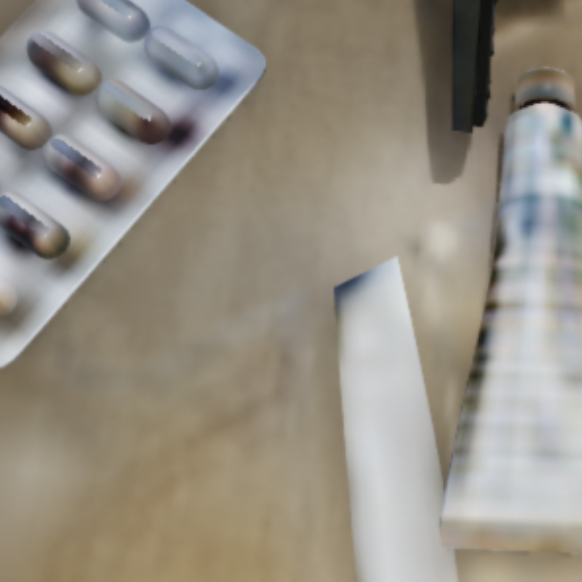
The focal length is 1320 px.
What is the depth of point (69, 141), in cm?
28.7
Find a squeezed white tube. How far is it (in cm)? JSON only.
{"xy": [514, 487], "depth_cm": 26.2}
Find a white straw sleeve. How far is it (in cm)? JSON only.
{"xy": [397, 491], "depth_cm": 26.3}
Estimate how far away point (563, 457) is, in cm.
26.4
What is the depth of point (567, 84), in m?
0.29
